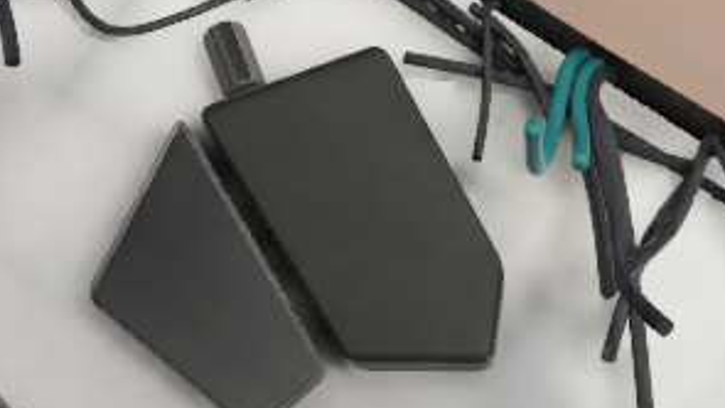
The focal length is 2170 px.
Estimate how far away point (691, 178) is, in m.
0.703
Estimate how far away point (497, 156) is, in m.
0.717
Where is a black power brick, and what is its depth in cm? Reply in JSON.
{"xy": [360, 232], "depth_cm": 68.7}
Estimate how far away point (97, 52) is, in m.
0.721
